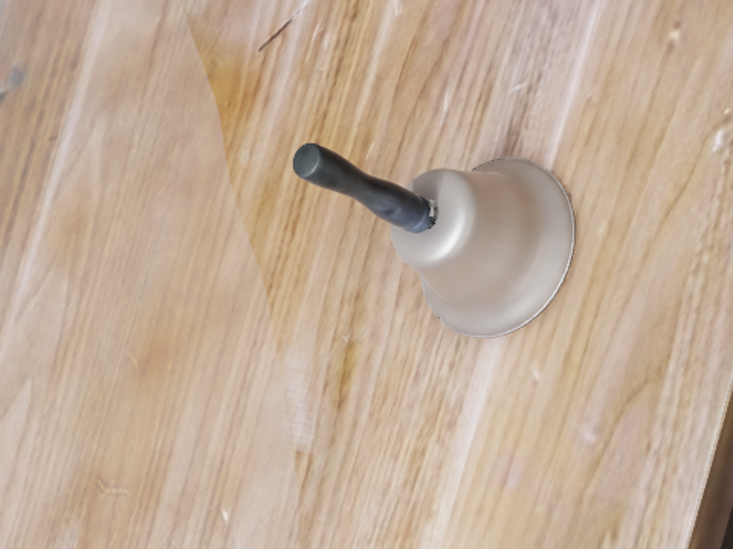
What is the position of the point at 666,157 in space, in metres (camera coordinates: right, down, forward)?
(0.117, -0.046, 0.966)

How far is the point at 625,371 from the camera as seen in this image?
3.125 ft

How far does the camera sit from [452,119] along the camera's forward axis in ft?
3.40

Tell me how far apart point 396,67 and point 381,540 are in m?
0.21

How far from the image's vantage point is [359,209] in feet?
3.46

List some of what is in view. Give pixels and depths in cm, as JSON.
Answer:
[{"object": "bell", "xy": [513, 246], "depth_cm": 97.0}]

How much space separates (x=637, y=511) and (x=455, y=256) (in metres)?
0.12

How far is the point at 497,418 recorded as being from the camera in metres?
0.98

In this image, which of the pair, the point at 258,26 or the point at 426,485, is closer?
the point at 426,485

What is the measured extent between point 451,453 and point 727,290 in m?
0.14

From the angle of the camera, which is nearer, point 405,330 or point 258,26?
point 405,330

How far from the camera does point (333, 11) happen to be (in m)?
1.09

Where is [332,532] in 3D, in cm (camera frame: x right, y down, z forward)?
(-1.4, 10.7, 102.0)

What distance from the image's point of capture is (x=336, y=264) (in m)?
1.06

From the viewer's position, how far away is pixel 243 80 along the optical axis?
44.04 inches

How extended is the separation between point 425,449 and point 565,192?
0.12 meters

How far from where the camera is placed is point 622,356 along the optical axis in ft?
3.13

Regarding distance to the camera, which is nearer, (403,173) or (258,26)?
(403,173)
